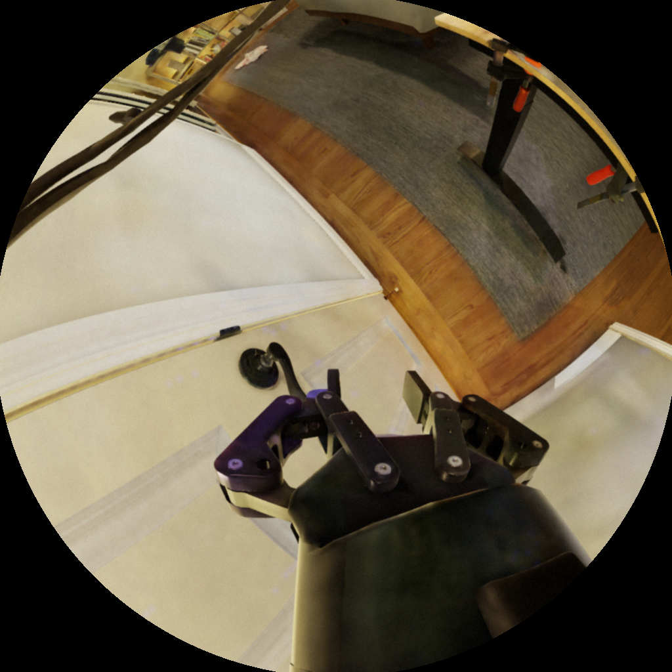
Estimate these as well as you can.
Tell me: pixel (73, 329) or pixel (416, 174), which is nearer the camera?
pixel (73, 329)
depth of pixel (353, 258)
42 inches
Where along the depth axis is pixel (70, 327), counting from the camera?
5 inches
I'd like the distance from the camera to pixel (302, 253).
27 inches
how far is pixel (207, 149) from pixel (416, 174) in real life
39 inches
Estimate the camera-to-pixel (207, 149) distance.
28 inches
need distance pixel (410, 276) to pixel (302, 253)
23 inches
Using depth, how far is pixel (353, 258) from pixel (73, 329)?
41 inches
